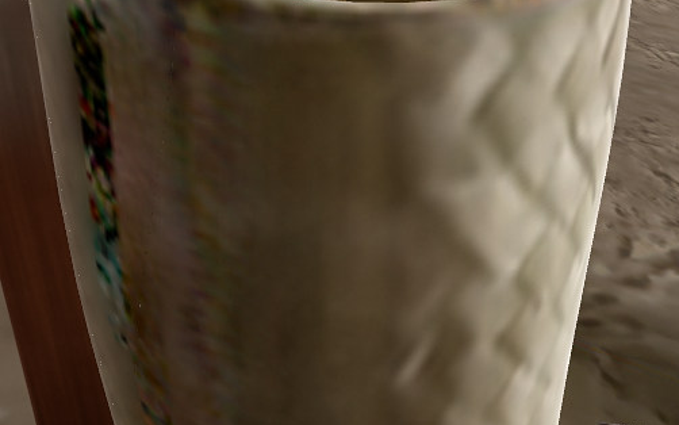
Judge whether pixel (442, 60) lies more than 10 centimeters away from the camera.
no
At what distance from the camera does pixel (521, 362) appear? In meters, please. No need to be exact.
0.09
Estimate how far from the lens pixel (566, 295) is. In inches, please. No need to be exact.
4
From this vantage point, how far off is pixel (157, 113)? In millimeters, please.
66
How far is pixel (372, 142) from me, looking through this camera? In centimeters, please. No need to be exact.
7
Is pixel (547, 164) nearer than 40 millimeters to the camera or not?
no
